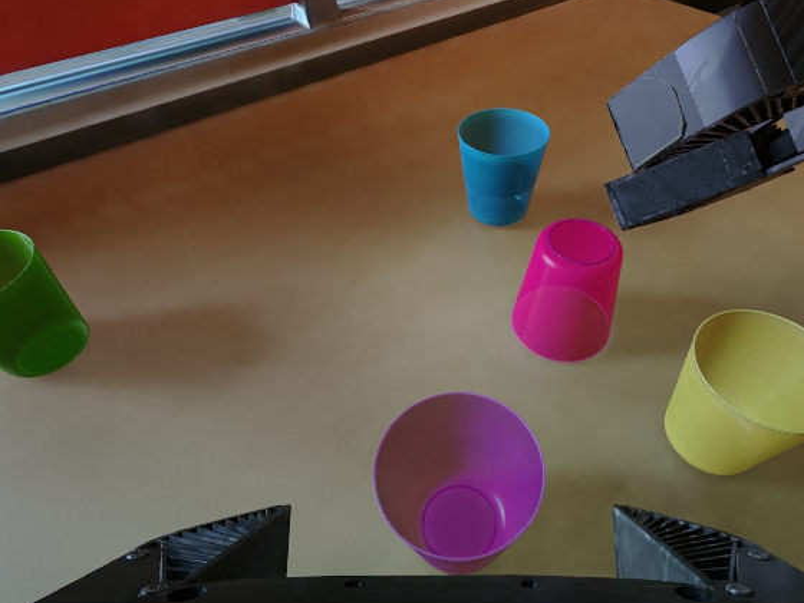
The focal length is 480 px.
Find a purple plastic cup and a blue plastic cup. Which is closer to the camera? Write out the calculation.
Purple plastic cup: pixel (461, 493), depth: about 29.1 cm
Blue plastic cup: pixel (513, 135), depth: about 44.1 cm
Depths: 29.1 < 44.1
Closer to the camera: purple plastic cup
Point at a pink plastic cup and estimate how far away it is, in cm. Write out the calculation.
Location: (559, 326)
Edge pixels: (548, 360), (594, 222)
Size in pixels = sqrt((594 - 548)^2 + (360 - 222)^2) = 145 px
Actual size: about 10.4 cm
Depth = focal length * actual size / size in pixels = 480 * 10.4 / 145 = 34.4 cm
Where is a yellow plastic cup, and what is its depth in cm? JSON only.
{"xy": [764, 408], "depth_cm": 30.2}
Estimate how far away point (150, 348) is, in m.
0.362
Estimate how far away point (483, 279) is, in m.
0.409
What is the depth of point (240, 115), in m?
0.589
